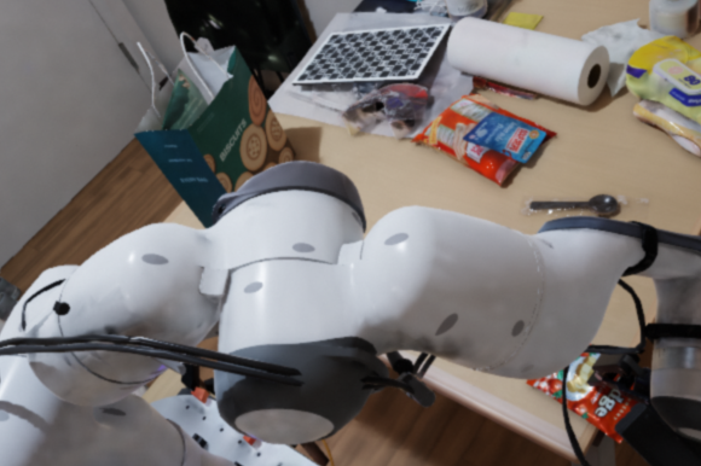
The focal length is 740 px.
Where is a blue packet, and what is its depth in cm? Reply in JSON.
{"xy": [486, 129], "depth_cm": 130.7}
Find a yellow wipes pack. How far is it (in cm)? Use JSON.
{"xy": [690, 71], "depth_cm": 120.6}
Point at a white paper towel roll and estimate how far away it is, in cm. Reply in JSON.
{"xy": [545, 59], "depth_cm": 128.1}
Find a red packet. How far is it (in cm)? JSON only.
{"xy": [449, 121], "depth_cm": 134.5}
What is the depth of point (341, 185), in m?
0.58
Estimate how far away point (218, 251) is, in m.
0.56
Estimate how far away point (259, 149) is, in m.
1.35
